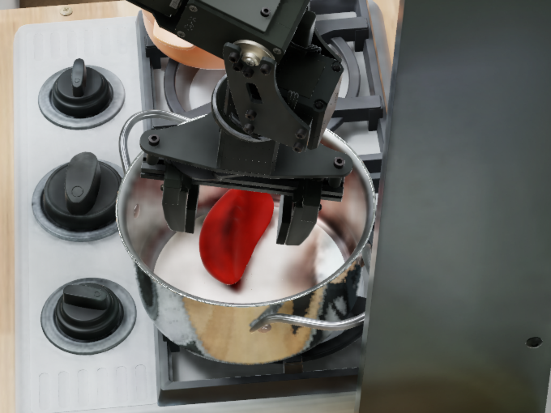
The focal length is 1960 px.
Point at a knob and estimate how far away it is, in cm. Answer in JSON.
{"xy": [79, 189], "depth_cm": 105.5}
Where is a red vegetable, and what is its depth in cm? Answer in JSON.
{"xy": [244, 213], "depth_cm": 102.9}
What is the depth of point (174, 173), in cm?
95.1
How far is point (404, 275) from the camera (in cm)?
87.9
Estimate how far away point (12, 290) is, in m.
1.058
